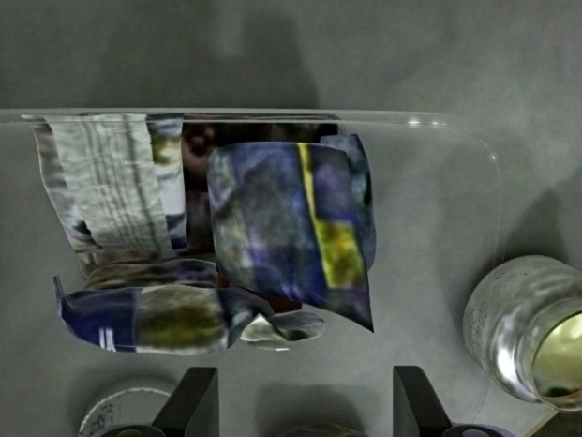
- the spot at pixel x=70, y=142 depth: 17.7cm
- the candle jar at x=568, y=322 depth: 28.1cm
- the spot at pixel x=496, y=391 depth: 34.2cm
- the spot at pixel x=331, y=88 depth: 28.1cm
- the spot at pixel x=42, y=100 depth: 26.4cm
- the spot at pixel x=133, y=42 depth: 26.3cm
